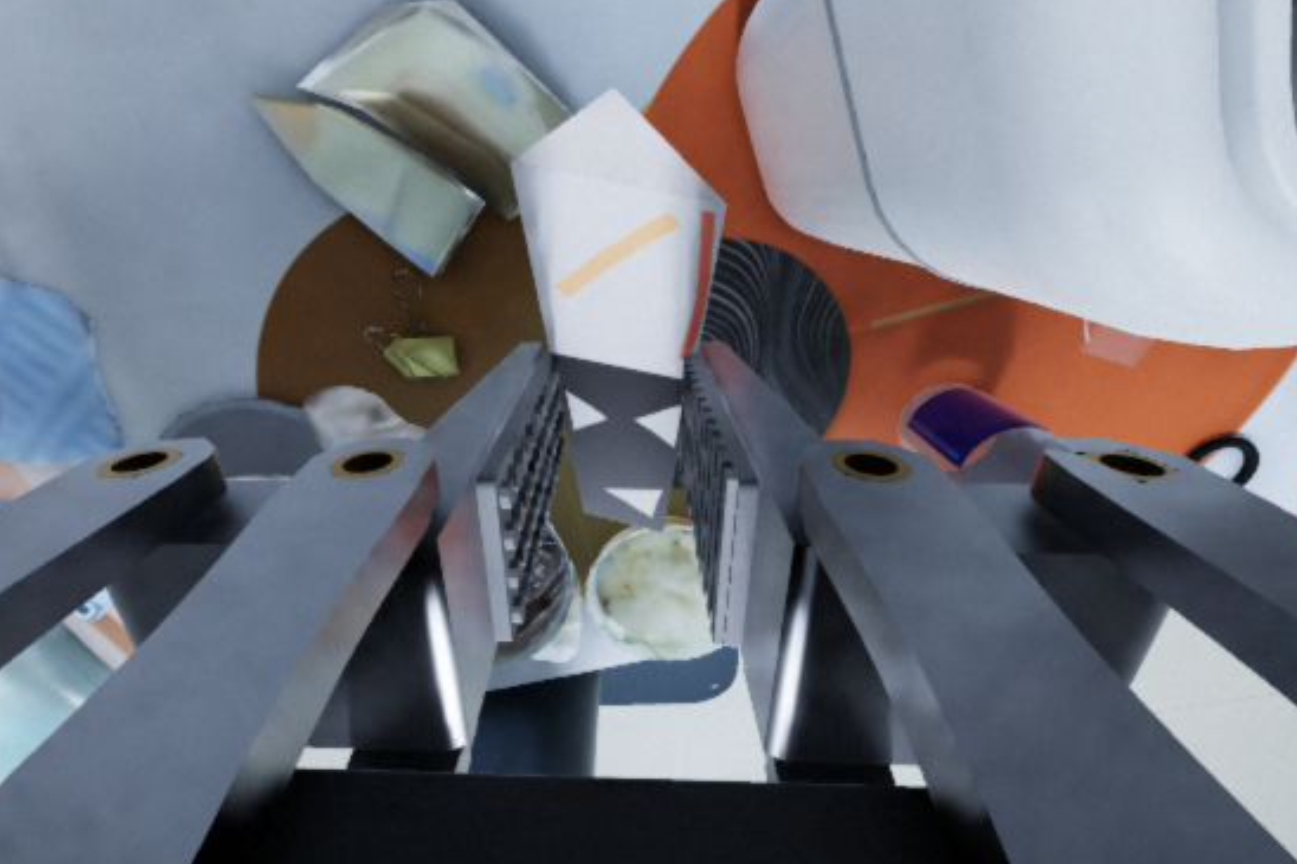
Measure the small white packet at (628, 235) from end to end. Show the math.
Actual size: about 6.3 cm
Edge pixels: (599, 97), (676, 465)
Size in pixels = sqrt((676 - 599)^2 + (465 - 97)^2) = 376 px
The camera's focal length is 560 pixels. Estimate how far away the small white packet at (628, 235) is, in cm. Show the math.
Depth = focal length * actual size / size in pixels = 560 * 6.3 / 376 = 9.4 cm
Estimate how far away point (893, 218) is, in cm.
15.9
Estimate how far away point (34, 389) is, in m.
0.39
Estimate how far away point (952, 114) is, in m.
0.11
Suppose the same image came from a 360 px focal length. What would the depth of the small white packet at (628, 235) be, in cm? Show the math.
Depth = focal length * actual size / size in pixels = 360 * 6.3 / 376 = 6.0 cm
